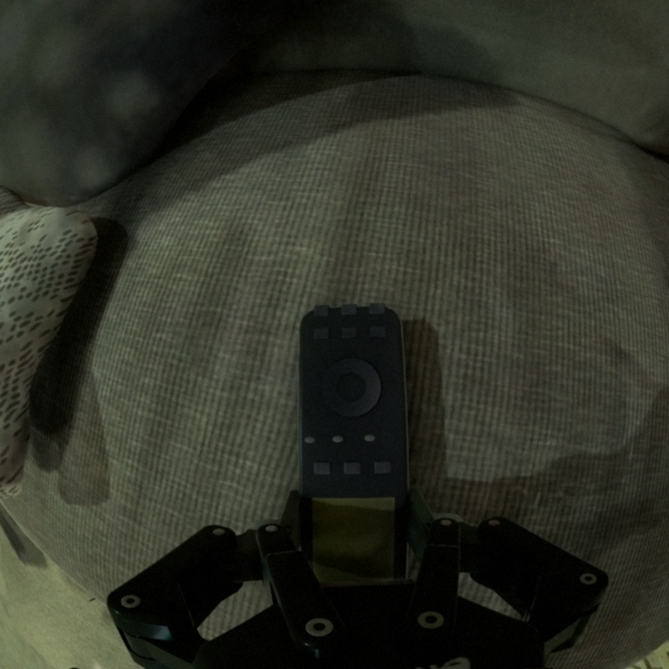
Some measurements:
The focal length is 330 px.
depth of the long black remote control at column 343, row 412 (centimeters) = 15
depth of point column 545, row 468 (centimeters) = 16
point column 102, row 602 camera distance (centimeters) = 17
point column 213, row 93 range from camera (centimeters) = 30
measured depth of point column 173, row 527 (centimeters) = 18
foreground pick, point column 203, row 106 vs point column 379, row 566 = point column 379, row 566
